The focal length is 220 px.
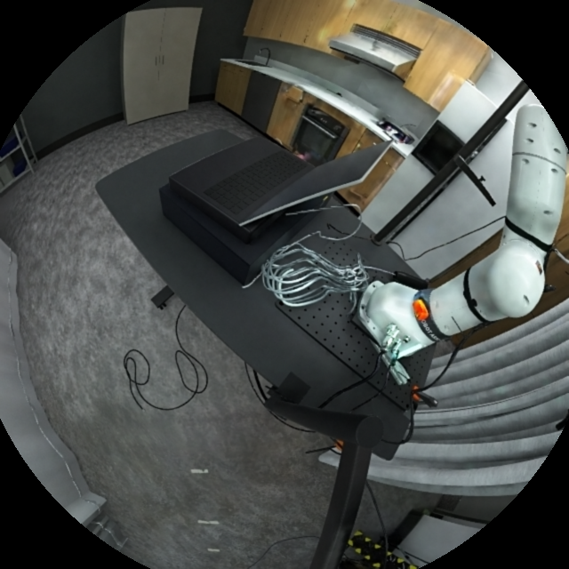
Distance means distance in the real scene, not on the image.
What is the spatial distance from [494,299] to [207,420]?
129.4 centimetres

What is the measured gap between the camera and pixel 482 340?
4.676 feet

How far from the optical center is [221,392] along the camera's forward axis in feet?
3.558

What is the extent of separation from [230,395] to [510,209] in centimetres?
135.0

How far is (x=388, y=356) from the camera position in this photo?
0.462 meters

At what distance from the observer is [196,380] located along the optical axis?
1073 mm

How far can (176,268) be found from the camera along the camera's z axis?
0.446 m

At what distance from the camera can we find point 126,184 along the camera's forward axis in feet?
1.638

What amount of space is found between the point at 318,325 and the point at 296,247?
218 mm

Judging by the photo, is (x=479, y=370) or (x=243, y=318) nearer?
(x=243, y=318)

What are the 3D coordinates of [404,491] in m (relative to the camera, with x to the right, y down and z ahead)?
(0.955, 1.652, 0.965)

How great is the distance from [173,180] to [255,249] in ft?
0.788

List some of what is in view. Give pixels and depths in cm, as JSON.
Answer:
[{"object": "laptop", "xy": [260, 196], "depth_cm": 42.8}]

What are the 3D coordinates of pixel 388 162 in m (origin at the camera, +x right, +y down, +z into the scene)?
(0.872, -1.029, 1.479)

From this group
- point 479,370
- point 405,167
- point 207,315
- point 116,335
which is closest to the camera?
point 207,315

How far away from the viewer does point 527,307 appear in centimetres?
15.3

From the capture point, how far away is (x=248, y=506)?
2.546 ft

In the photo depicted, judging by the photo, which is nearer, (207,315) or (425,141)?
(207,315)
